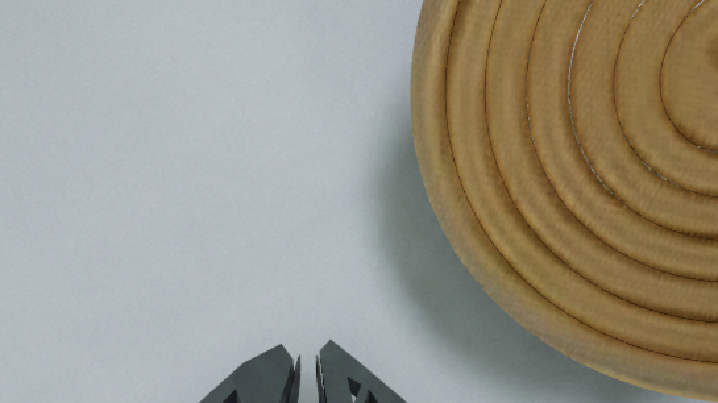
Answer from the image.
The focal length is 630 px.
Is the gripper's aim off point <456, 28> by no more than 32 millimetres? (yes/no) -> no
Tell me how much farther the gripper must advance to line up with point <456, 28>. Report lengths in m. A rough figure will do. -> about 0.03 metres
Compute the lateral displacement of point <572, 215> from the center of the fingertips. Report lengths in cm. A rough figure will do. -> right: 5 centimetres
